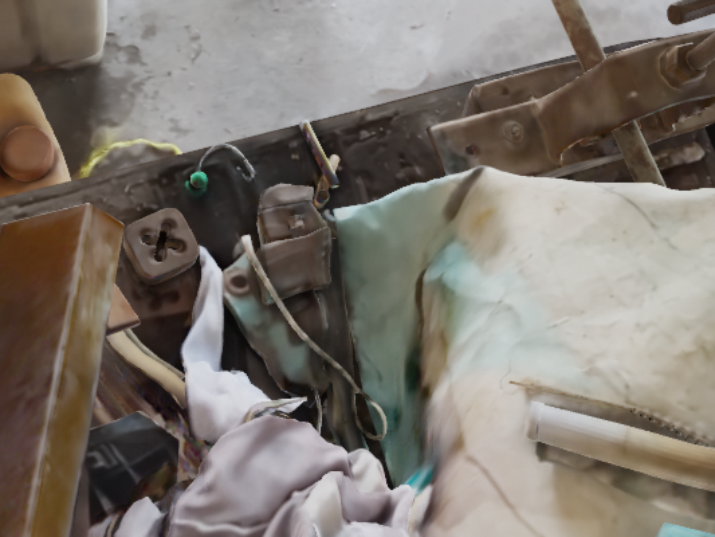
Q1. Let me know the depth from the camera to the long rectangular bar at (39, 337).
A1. 20.2 in

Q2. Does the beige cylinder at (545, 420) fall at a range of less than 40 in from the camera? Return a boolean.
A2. true

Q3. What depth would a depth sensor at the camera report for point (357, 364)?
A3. 26.6 in

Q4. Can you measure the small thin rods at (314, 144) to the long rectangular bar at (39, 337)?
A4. 11.2 in

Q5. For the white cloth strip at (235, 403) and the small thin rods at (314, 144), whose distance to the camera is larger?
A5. the small thin rods

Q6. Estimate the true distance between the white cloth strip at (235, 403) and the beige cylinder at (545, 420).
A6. 8.2 in

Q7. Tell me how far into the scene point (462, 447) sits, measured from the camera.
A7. 20.8 in

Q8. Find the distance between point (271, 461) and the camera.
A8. 20.3 in

